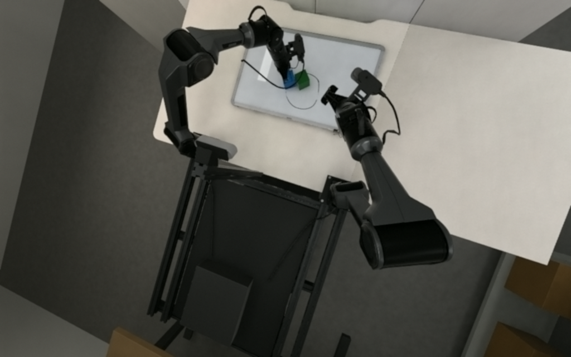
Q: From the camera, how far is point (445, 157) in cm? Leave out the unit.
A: 67.7
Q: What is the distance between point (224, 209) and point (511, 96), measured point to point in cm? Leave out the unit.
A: 119.1
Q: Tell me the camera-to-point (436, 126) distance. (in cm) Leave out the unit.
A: 68.2
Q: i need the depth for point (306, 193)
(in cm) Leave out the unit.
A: 129.7
